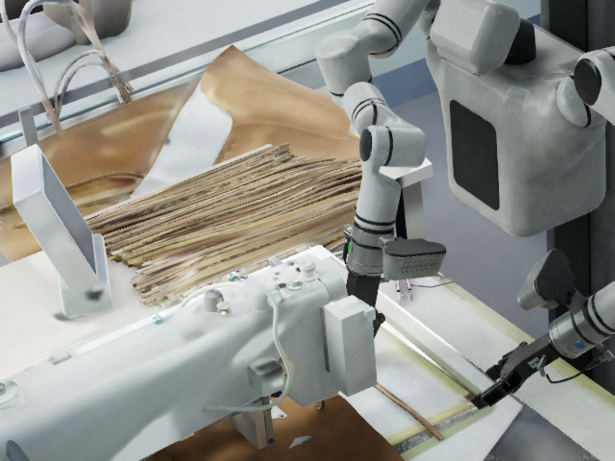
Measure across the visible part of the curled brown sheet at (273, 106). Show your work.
True size: about 26.5 cm
Endpoints: (204, 70), (330, 136)
Apparent size = sqrt((330 - 204)^2 + (136 - 70)^2) = 142 px
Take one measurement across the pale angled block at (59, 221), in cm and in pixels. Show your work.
True size: about 27.8 cm
Endpoints: (25, 148), (100, 311)
Apparent size = sqrt((100 - 25)^2 + (311 - 148)^2) = 179 px
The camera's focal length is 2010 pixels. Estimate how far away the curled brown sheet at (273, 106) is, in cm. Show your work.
Depth = focal length * true size / apparent size = 2010 * 26.5 / 142 = 375.1 cm
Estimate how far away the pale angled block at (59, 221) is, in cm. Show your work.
Depth = focal length * true size / apparent size = 2010 * 27.8 / 179 = 312.2 cm
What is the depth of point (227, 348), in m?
2.579
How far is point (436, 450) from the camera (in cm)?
274.8
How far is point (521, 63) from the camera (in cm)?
296.0
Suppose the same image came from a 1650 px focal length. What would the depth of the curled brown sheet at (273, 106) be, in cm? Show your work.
Depth = focal length * true size / apparent size = 1650 * 26.5 / 142 = 307.9 cm
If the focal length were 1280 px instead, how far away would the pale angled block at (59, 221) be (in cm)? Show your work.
Depth = focal length * true size / apparent size = 1280 * 27.8 / 179 = 198.8 cm
